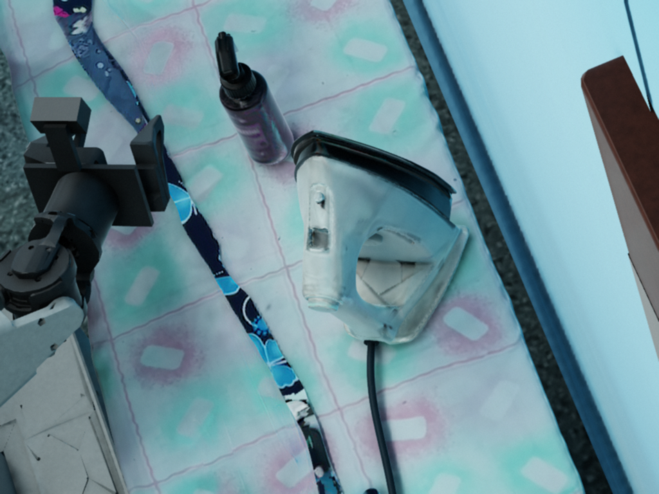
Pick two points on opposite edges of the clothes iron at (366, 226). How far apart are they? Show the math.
True size ≈ 13.8 cm
Opposite edges: (334, 315), (393, 154)
Size in pixels = sqrt((393 - 334)^2 + (315 - 154)^2) = 171 px
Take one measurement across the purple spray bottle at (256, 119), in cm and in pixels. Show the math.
True size ≈ 4.3 cm
Opposite edges: (236, 130), (279, 108)
Size in pixels = sqrt((279 - 236)^2 + (130 - 108)^2) = 48 px
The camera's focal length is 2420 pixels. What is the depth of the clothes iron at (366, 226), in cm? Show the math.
Depth = focal length * true size / size in pixels = 2420 * 13.8 / 171 = 195.3 cm
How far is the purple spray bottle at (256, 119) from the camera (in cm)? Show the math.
Depth = focal length * true size / size in pixels = 2420 * 4.3 / 48 = 216.8 cm
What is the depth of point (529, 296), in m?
3.019
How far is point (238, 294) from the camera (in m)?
2.146
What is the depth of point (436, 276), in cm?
209.3
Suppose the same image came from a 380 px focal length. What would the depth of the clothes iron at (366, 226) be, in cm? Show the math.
Depth = focal length * true size / size in pixels = 380 * 13.8 / 171 = 30.7 cm
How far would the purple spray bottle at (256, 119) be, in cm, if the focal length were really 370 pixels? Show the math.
Depth = focal length * true size / size in pixels = 370 * 4.3 / 48 = 33.1 cm
